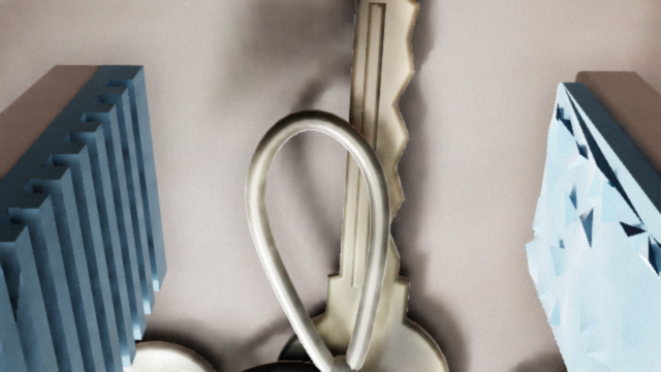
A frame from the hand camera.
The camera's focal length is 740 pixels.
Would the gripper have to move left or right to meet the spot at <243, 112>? left
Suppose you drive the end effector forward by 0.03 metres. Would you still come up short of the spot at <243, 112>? no
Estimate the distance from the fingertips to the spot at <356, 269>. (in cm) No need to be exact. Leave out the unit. 2
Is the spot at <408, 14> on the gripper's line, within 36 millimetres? yes
